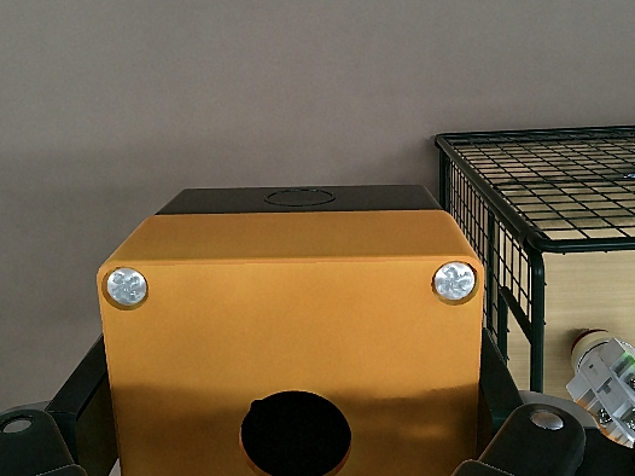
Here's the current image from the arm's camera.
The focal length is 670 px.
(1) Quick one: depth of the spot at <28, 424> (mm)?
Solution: 112 millimeters.
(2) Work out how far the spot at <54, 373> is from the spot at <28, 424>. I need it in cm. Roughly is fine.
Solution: 44 centimeters.
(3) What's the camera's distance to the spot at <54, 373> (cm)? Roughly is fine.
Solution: 52 centimeters.
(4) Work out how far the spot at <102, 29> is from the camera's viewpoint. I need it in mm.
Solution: 446 millimeters.
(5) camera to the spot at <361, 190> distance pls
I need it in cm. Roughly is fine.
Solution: 18 centimeters.
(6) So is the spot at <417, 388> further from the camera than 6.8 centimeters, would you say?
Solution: Yes.
